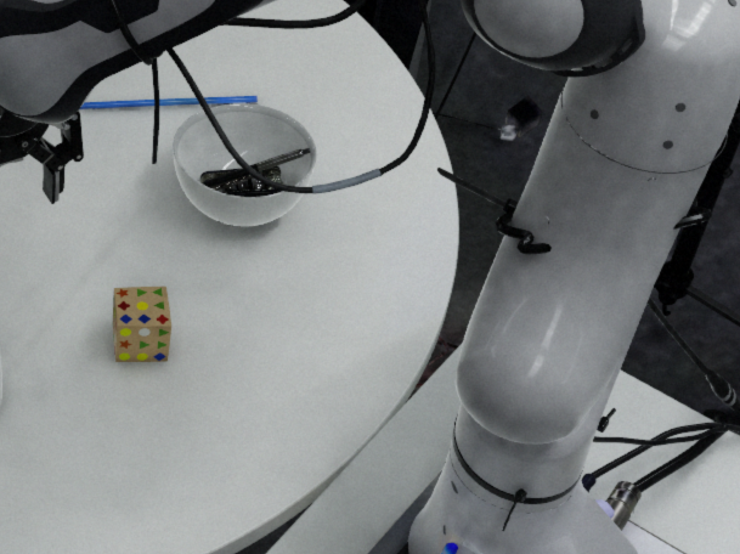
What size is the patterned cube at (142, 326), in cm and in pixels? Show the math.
Physical span ≈ 7.5 cm
Endpoints: (142, 287), (142, 362)
Span in pixels = 362 - 287 = 75 px
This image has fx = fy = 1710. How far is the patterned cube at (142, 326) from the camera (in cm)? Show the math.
Distance from the camera = focal length × physical span / span in pixels = 1710 × 7.5 / 75 = 171.0 cm
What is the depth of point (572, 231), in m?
1.181
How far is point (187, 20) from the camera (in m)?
1.169
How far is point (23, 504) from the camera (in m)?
1.595
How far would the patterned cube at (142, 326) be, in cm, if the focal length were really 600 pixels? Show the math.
Distance from the camera = focal length × physical span / span in pixels = 600 × 7.5 / 75 = 60.0 cm
